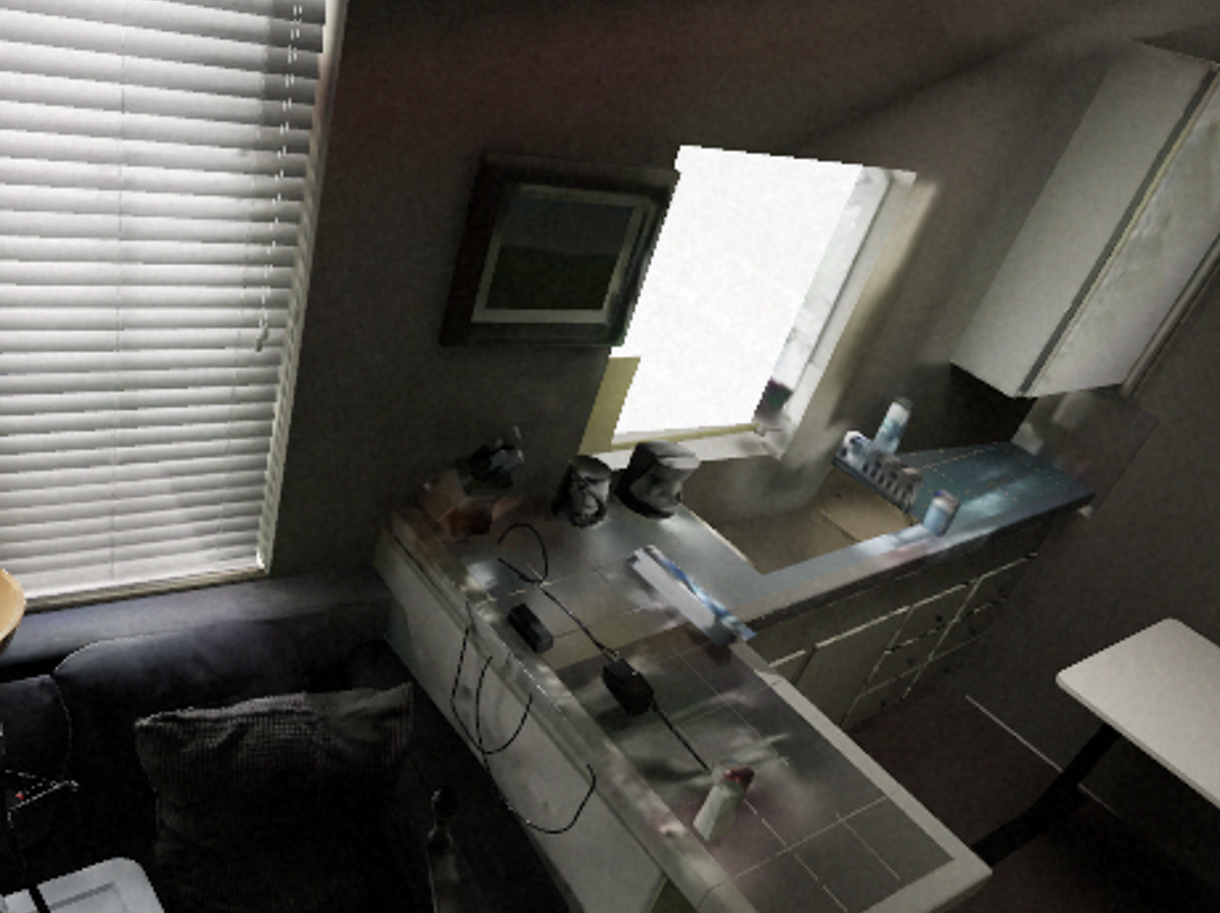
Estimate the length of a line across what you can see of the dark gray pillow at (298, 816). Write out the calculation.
True size ≈ 47.7 cm
Edge pixels: (156, 828), (386, 809)
Size in pixels = √((386 - 156)² + (828 - 809)²) = 231 px
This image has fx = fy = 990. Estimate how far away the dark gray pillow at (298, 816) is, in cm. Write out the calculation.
Depth = focal length · true size / size in pixels = 990 · 47.7 / 231 = 204.4 cm
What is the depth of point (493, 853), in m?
2.02
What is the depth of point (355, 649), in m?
2.42
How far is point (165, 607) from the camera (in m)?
2.17
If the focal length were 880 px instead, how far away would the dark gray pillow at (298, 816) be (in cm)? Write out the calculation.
Depth = focal length · true size / size in pixels = 880 · 47.7 / 231 = 181.7 cm
